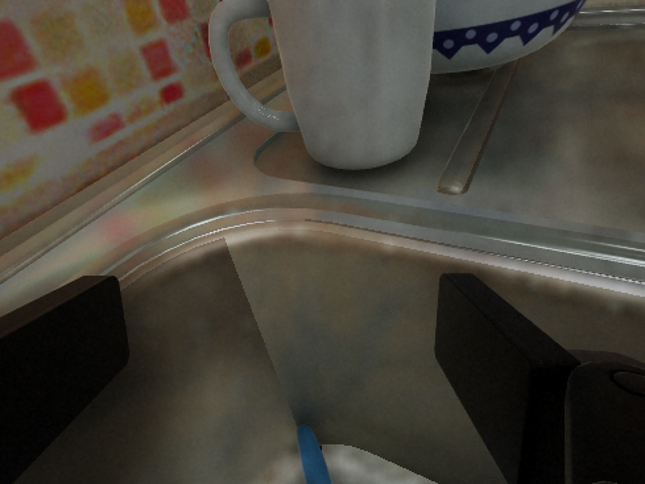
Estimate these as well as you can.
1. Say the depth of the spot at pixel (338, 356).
7.0 inches.
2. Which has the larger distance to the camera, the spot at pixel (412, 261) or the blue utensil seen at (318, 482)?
The blue utensil seen at (318, 482).
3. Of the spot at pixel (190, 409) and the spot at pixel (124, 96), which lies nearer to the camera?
The spot at pixel (190, 409).
